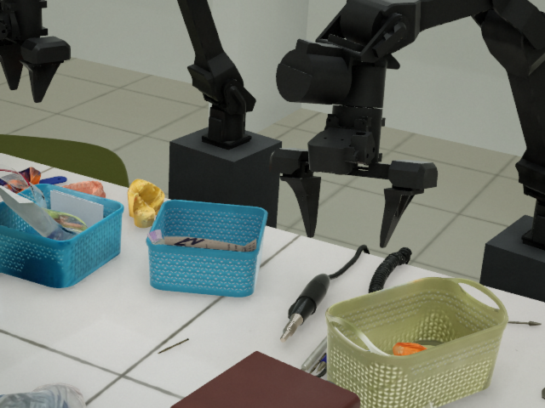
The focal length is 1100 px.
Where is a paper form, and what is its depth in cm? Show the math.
Pixel: (206, 243)
Edge pixels: (164, 242), (256, 245)
Size in the image = sqrt((256 - 164)^2 + (245 - 242)^2) = 92 px
Actual size: about 11.4 cm
Distance = focal length * actual size / size in the image = 1100 * 11.4 / 92 = 136.3 cm
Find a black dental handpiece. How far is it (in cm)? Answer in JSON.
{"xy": [309, 302], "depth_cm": 134.3}
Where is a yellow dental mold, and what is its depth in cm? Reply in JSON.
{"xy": [148, 206], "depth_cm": 157.0}
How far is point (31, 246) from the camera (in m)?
1.372
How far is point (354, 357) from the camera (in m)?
1.151
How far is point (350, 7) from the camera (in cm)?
121.7
